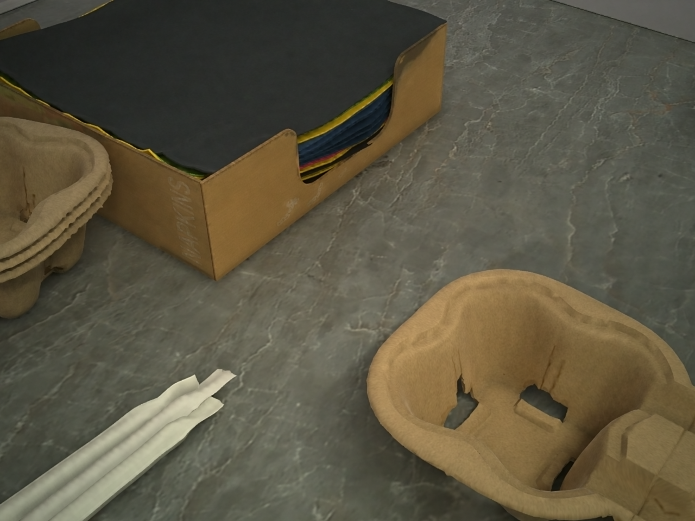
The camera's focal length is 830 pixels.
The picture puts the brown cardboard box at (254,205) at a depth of 40.9 cm.
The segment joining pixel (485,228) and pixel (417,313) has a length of 12.8 cm.
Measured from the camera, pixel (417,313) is 32.8 cm away.
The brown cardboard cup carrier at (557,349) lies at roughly 33.1 cm from the camera.
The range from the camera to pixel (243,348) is 37.7 cm.
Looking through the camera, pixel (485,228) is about 44.1 cm away.
